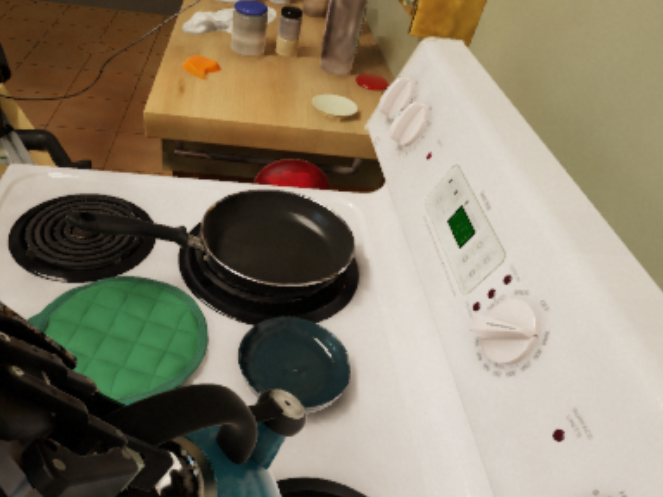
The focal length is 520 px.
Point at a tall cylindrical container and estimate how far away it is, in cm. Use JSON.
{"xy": [344, 37], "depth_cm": 113.2}
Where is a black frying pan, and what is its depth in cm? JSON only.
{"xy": [271, 235], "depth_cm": 72.9}
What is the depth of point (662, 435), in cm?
28.7
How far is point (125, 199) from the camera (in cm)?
77.4
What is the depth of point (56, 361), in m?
0.239
